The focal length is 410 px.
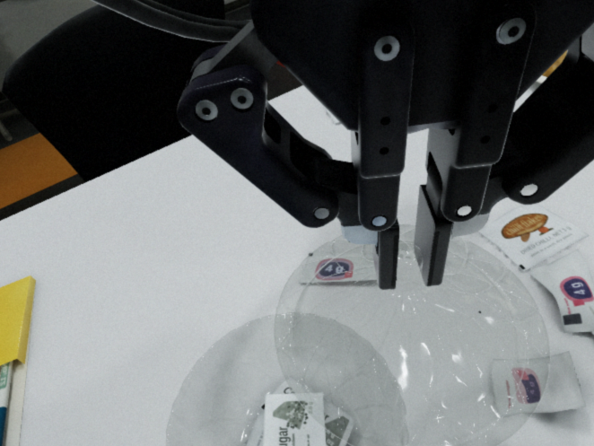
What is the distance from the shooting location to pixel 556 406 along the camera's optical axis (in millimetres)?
232

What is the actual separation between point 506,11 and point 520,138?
0.212 feet

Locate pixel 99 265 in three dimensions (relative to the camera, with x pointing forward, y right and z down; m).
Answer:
(0.390, -0.191, 0.041)

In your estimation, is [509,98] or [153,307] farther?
[153,307]

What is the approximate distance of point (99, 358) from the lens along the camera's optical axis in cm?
31.7

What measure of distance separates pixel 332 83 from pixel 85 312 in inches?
13.18

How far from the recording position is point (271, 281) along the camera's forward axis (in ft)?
1.120

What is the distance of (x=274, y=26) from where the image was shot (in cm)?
9.2

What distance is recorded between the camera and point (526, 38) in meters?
0.089

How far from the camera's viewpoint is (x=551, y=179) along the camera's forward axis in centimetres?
12.2

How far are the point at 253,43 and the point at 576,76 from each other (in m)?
0.094

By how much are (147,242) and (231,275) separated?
10.5cm

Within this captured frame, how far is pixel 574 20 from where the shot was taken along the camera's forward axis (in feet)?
0.304

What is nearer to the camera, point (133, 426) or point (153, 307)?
point (133, 426)

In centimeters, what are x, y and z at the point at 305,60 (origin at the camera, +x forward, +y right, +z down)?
(9.8, 0.2, -3.9)

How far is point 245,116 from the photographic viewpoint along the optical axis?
0.345ft
